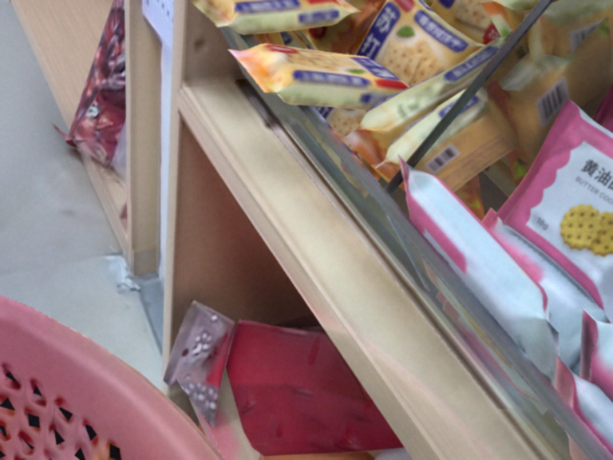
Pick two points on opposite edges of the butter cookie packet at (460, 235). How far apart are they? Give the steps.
Actual size ≈ 8.5 cm
Opposite edges: (399, 164), (559, 350)
Size in the image = sqrt((559 - 399)^2 + (350 - 164)^2) = 245 px
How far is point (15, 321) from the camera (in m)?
0.265
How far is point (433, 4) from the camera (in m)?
0.348
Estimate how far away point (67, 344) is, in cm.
26.1
